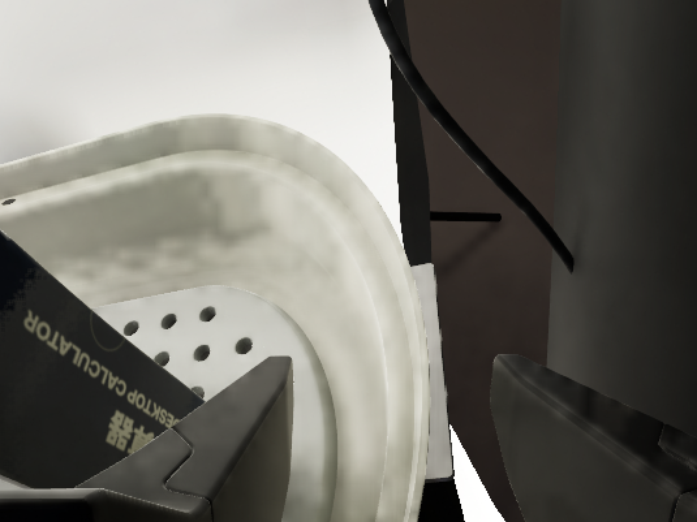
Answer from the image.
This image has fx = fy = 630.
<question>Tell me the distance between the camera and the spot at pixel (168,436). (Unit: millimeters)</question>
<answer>73</answer>
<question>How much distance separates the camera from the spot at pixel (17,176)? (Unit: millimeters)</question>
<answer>235</answer>
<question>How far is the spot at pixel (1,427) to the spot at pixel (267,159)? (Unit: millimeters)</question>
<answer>122</answer>
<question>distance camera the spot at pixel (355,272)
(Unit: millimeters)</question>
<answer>178</answer>
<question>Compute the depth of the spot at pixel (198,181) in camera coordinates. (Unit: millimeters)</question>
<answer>221</answer>
